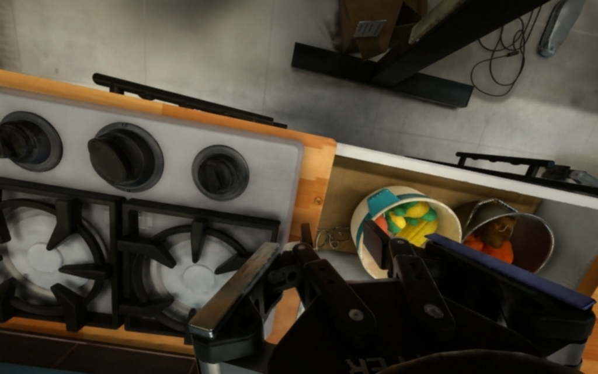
Which is further off, the surface at x=116, y=86 or the surface at x=583, y=347?
the surface at x=116, y=86
How far back is the surface at x=488, y=208 relative to the surface at x=137, y=234, as seen by the camera?
about 80 millimetres
The surface at x=596, y=144 is it farther from camera than the brown plush toy near x=503, y=230? True or false?
true
What's the front-to-back distance from the surface at x=257, y=221 to the small yellow green plush frog near x=402, y=210, relative to the camera?
about 81 millimetres
What is the depth value of the surface at x=55, y=30?
about 658 millimetres
